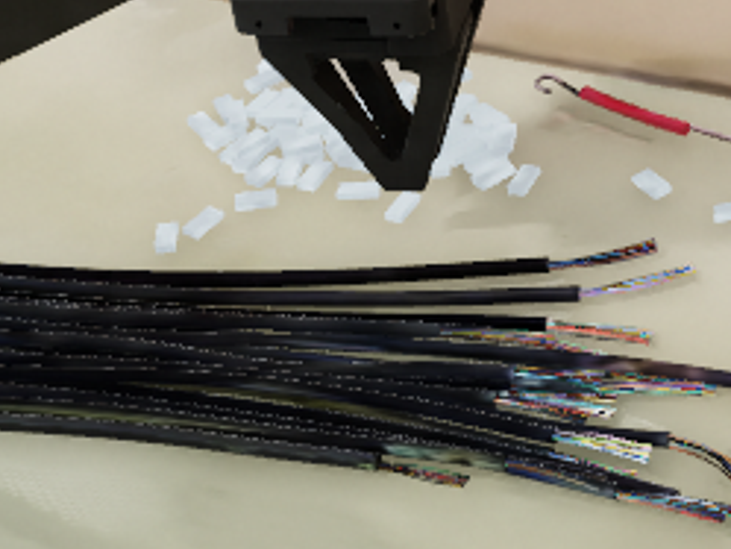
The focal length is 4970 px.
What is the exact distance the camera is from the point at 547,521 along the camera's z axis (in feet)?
4.95

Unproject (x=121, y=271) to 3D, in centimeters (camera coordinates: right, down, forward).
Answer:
(-8.0, -0.1, 164.4)

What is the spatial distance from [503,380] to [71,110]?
249 millimetres

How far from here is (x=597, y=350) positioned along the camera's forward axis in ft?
5.16

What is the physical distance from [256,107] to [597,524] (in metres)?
0.27

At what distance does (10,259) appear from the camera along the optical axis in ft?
5.49

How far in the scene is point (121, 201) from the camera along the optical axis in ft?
5.54

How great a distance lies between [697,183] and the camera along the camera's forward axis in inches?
64.54

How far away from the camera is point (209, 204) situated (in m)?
1.68

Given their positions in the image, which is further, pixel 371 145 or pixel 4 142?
pixel 4 142

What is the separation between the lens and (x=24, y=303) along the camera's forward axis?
1629 mm

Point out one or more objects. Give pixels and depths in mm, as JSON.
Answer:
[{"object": "cable", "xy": [98, 277], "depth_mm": 1646}, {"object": "thin wire", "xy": [620, 107], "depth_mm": 1668}]

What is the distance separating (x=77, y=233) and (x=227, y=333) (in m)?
0.10

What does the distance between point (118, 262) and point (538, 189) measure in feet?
0.47

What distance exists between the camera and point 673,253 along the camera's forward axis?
5.280 feet

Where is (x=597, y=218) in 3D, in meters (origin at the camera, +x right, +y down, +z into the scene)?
(0.076, -0.018, 1.633)
